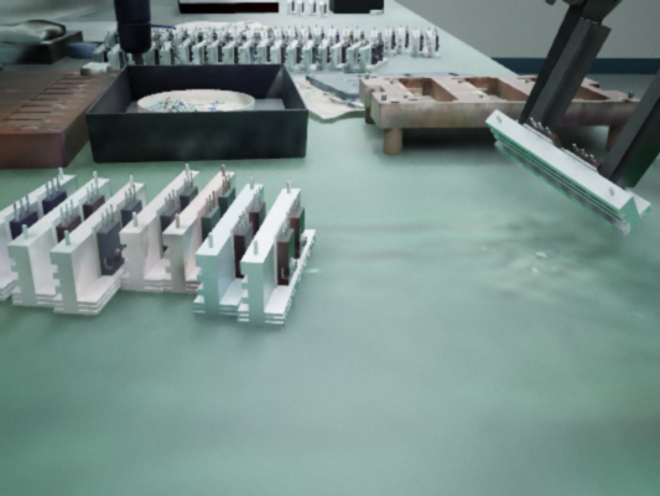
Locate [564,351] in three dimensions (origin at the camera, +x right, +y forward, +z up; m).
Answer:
(0.090, 0.274, -0.040)

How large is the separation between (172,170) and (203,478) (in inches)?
12.40

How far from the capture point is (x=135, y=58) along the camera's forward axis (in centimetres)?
71.1

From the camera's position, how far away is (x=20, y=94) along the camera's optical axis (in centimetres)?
59.8

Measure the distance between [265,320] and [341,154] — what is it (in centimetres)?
26.6

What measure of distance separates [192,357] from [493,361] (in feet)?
0.373

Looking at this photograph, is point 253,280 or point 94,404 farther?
point 253,280

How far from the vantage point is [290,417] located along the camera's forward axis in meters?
0.233

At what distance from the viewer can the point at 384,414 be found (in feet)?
0.771

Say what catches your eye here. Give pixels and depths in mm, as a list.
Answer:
- silver heat sink bar (535, 146): 374 mm
- black tray (108, 118): 485 mm

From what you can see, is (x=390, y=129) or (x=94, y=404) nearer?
(x=94, y=404)

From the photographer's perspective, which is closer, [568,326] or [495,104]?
[568,326]

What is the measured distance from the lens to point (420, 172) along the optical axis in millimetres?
489

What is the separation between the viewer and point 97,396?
24.2cm

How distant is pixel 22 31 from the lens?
0.934 m

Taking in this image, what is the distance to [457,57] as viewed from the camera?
1.009m

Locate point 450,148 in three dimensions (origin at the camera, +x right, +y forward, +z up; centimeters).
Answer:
(9.4, 55.1, 7.8)

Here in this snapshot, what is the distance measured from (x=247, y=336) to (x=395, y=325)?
6.1 centimetres
